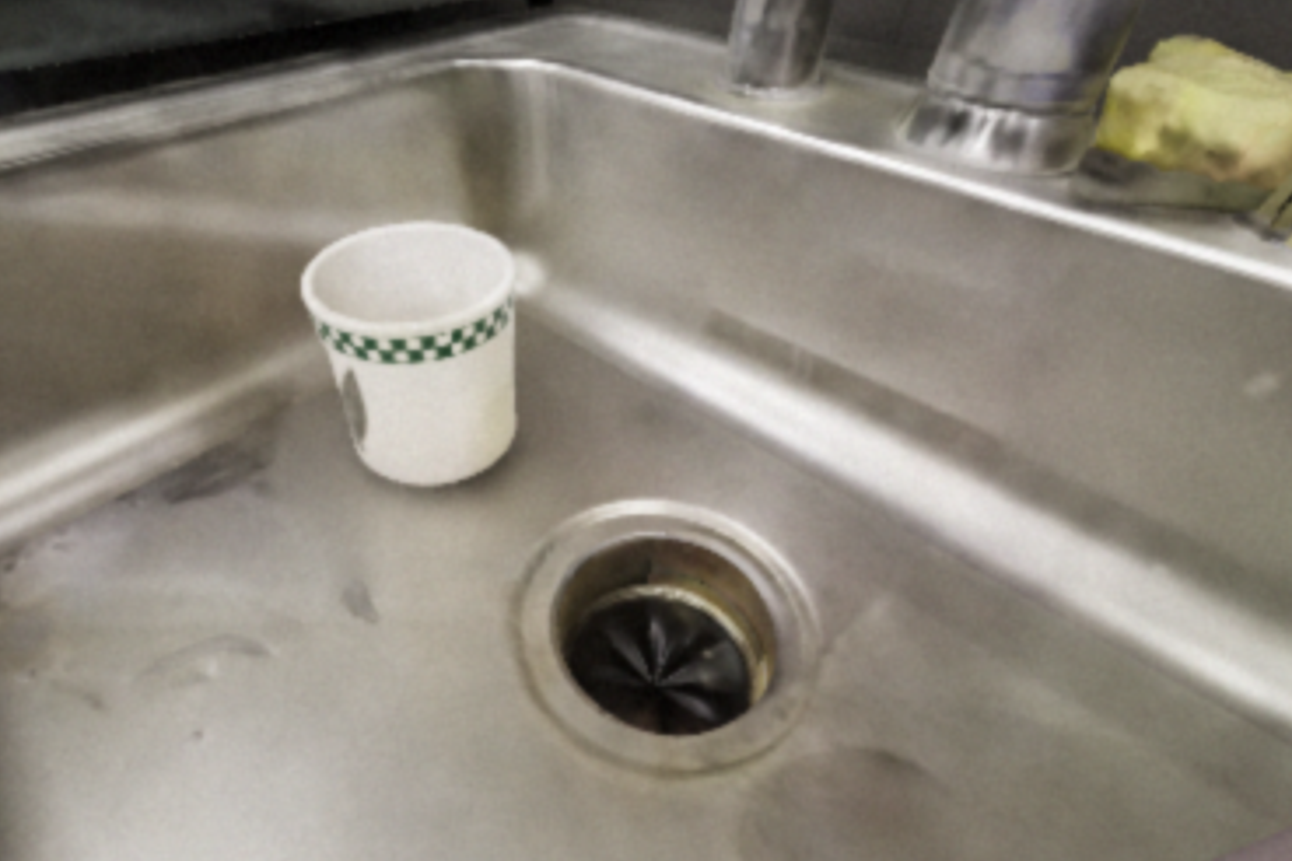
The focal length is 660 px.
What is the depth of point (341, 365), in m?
0.25
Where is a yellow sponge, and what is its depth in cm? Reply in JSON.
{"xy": [1188, 124], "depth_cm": 19.1}
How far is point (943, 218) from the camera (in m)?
0.23
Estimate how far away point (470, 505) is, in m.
0.29
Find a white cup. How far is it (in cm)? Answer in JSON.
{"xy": [446, 421], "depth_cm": 26.3}
